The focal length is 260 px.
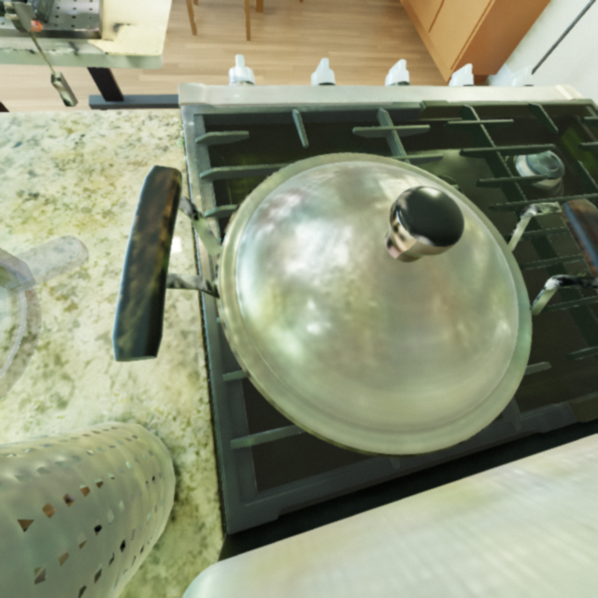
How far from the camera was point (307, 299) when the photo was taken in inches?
6.90

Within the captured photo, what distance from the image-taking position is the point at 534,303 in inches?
8.62

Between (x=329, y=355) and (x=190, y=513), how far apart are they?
203 millimetres

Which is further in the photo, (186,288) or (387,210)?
(387,210)

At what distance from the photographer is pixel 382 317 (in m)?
0.17

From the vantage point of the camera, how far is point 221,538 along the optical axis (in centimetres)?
22.6

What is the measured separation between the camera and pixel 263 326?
0.18 metres

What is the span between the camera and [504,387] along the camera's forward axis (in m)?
0.20

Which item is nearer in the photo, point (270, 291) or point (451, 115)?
point (270, 291)

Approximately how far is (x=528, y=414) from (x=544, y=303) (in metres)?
0.14

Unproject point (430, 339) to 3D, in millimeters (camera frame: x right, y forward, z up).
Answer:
(88, 172, -27)

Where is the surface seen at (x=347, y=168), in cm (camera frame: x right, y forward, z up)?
(4.3, 22.8, 11.6)

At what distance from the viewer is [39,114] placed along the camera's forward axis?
0.35 meters

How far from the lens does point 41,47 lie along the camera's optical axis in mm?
436

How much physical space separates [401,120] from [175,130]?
0.36 m

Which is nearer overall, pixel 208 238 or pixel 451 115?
pixel 208 238

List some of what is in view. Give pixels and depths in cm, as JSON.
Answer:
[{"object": "stove grate", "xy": [256, 511], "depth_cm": 21.6}, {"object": "large pan", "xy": [160, 192], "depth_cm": 17.9}, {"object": "stove knob", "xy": [400, 68], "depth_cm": 45.1}, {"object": "pan lid", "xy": [391, 306], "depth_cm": 17.4}]

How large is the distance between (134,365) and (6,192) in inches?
10.61
